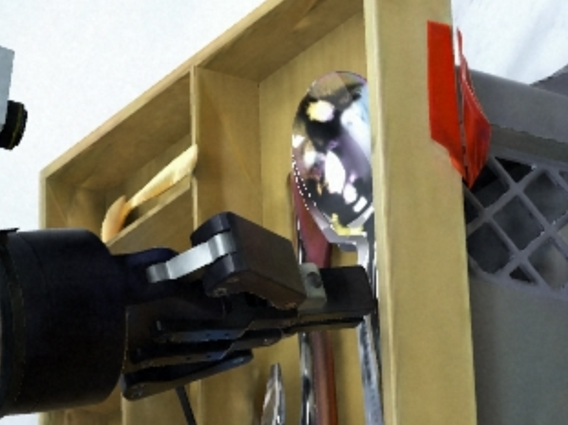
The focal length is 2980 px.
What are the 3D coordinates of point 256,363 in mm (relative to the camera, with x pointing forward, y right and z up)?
(1387, -13, -71)

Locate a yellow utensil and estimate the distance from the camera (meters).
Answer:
(176,176), 1.423 meters

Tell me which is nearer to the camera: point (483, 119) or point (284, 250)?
point (284, 250)

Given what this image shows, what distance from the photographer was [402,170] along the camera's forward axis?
1.281m

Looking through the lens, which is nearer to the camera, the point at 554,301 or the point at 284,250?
the point at 284,250

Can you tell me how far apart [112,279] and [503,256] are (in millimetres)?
324

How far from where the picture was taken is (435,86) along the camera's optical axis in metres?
1.309

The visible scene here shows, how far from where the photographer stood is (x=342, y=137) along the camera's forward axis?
1.330 m

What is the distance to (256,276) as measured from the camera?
46.82 inches

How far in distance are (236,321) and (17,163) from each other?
642 millimetres

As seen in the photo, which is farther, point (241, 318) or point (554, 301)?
point (554, 301)

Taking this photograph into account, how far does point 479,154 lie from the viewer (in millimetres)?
1315

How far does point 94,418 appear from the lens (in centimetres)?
150.8

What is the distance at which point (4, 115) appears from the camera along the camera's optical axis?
3.864ft

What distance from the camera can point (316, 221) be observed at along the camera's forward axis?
1.337 metres

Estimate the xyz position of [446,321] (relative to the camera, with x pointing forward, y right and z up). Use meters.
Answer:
(1.264, 0.069, -0.046)

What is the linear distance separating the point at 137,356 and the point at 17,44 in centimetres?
75.0

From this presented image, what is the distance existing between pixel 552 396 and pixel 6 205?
0.601m
